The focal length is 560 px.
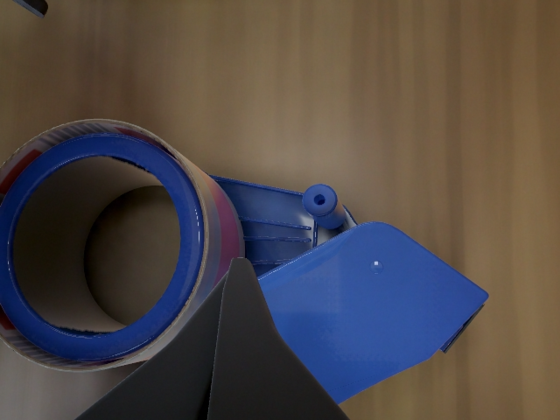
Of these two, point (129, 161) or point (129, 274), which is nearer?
point (129, 161)

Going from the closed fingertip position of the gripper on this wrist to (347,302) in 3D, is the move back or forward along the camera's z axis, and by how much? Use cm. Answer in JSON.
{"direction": "forward", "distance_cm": 3.5}

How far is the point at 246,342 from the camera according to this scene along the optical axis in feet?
0.227

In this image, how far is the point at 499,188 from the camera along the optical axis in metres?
0.204

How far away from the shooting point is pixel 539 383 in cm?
19.3

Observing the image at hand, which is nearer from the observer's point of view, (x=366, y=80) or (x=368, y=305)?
(x=368, y=305)

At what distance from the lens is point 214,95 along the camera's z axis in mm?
229

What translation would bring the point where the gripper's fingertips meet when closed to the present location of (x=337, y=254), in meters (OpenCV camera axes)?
(0.023, -0.004, 0.037)

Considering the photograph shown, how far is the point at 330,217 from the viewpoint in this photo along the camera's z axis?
0.586 ft

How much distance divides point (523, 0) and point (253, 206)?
0.420 ft

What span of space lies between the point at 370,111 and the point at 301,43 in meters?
0.040

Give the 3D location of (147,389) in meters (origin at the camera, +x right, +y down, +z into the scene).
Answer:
(-0.015, 0.020, 0.063)

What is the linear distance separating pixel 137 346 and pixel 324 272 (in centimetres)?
6.3

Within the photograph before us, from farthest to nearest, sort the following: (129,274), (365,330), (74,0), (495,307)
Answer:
(74,0) > (129,274) > (495,307) > (365,330)

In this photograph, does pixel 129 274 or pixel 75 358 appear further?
pixel 129 274

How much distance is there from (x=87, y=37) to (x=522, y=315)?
0.207m

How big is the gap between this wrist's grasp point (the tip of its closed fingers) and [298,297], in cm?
4.1

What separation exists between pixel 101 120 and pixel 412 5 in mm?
126

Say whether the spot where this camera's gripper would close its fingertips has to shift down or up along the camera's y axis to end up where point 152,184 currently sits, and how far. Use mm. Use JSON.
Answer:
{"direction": "up", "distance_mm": 26}

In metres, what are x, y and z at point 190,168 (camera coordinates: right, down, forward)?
(-0.027, -0.013, 0.171)

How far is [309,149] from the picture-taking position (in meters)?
0.219

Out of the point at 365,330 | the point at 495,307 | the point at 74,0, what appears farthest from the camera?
the point at 74,0

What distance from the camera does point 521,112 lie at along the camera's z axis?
206 millimetres

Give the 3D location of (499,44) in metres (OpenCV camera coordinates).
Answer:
(0.082, -0.062, 0.211)

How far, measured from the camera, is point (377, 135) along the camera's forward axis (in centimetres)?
21.5

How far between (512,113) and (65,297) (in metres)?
0.176

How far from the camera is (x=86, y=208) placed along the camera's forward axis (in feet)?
0.715
